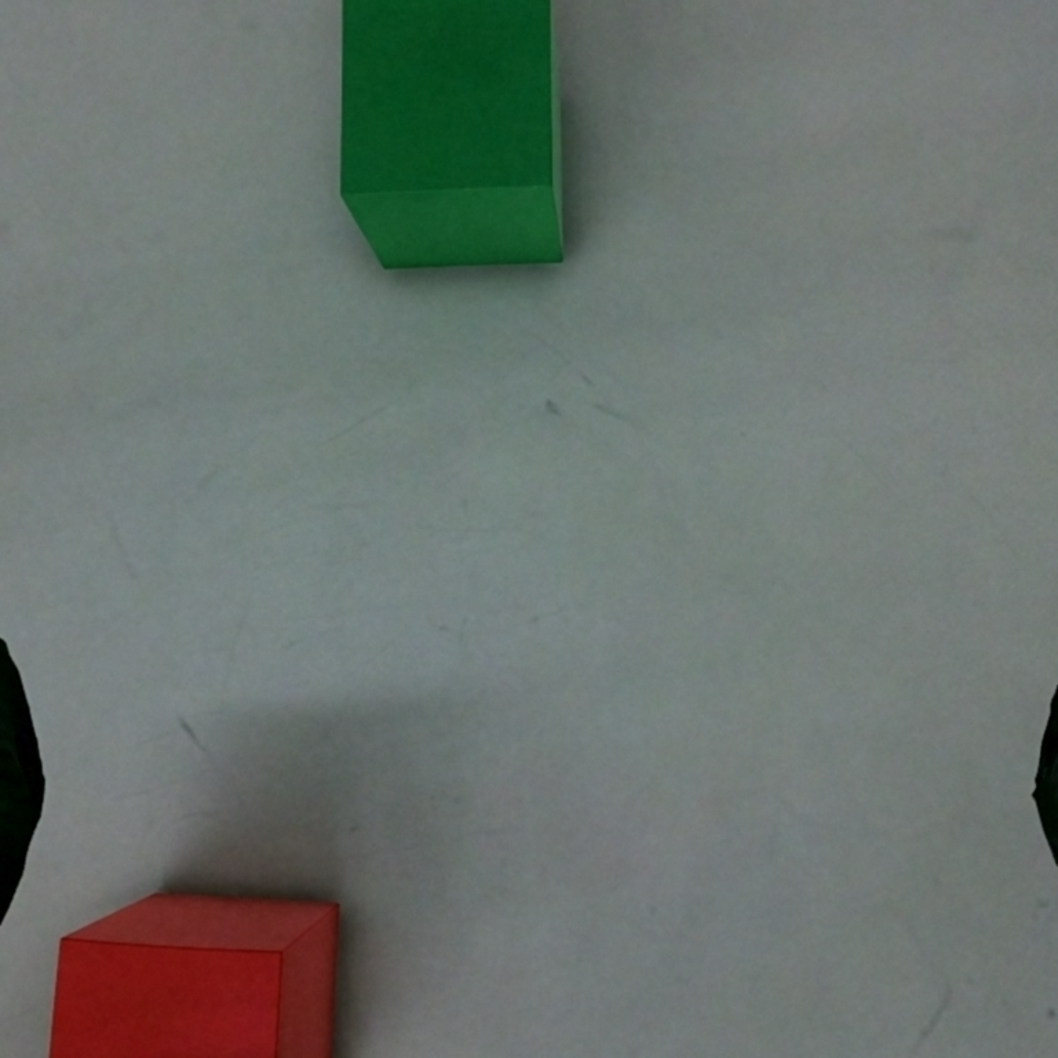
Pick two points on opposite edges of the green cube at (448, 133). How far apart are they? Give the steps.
Actual size ≈ 5.2 cm
Opposite edges: (341, 135), (560, 131)
Size in pixels = sqrt((560 - 341)^2 + (135 - 131)^2) = 219 px
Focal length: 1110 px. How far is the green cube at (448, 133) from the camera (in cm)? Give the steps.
Distance from the camera = focal length * actual size / size in pixels = 1110 * 5.2 / 219 = 26.4 cm
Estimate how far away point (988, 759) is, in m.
0.279
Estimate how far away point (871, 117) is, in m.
0.302
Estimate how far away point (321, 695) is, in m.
0.295
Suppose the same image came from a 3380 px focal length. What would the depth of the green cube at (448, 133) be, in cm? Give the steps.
Distance from the camera = focal length * actual size / size in pixels = 3380 * 5.2 / 219 = 80.3 cm
